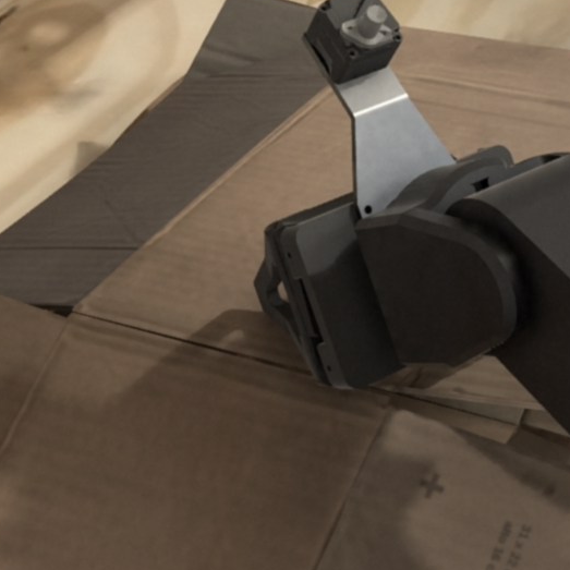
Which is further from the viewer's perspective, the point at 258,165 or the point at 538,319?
the point at 258,165

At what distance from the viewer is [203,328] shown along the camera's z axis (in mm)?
703

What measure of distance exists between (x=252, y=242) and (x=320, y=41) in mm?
164

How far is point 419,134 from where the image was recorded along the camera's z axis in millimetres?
622

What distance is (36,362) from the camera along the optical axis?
717 mm

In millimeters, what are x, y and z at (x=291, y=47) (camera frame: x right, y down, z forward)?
(4, -137, 948)

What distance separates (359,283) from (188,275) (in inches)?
5.76

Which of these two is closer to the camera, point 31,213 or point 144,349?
point 144,349

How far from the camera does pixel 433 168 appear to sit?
62.4cm

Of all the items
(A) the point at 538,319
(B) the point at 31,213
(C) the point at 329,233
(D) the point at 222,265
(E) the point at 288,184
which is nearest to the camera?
(A) the point at 538,319

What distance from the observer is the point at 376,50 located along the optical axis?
605mm

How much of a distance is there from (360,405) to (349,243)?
7.8 cm

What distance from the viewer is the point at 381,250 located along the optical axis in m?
0.58

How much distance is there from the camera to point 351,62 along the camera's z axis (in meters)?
0.60

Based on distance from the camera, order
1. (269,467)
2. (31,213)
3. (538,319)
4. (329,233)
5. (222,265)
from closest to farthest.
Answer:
(538,319), (329,233), (269,467), (222,265), (31,213)

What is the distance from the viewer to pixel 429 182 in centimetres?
58.2

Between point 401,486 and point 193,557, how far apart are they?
0.281 feet

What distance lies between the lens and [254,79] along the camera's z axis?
3.038 ft

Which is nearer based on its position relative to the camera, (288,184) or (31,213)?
(288,184)

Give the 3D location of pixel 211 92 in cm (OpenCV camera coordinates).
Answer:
(-4.1, -10.8, 92.6)

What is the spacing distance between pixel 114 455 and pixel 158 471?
0.02 meters

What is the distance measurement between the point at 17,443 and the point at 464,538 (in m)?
0.20

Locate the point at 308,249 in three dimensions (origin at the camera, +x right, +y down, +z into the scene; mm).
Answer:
(9, -13, 602)
